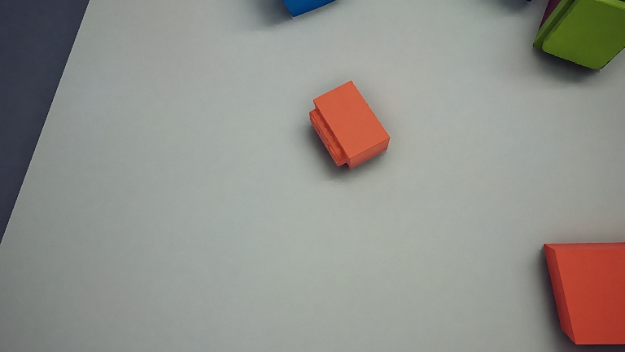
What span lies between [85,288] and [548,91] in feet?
0.73

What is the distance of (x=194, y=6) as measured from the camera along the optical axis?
0.621 ft

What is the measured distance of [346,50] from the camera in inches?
6.88

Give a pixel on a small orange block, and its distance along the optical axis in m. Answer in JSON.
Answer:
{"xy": [345, 121], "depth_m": 0.145}

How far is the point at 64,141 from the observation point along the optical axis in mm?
168

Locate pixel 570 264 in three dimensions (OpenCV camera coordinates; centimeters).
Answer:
(9.4, 3.2, 12.7)

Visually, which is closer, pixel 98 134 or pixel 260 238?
pixel 260 238

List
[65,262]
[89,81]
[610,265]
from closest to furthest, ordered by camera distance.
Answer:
[610,265] → [65,262] → [89,81]

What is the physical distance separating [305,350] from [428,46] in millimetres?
150

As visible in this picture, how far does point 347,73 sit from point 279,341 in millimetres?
123

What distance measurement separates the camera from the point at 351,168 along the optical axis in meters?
0.15

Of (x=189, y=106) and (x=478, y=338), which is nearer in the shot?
(x=478, y=338)

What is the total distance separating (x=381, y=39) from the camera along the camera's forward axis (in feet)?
0.57

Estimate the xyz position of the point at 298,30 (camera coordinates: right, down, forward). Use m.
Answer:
(-0.007, -0.075, 0.180)

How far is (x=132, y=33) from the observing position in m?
0.19

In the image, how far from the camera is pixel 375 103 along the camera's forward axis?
0.16 meters

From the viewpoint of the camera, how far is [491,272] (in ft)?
0.45
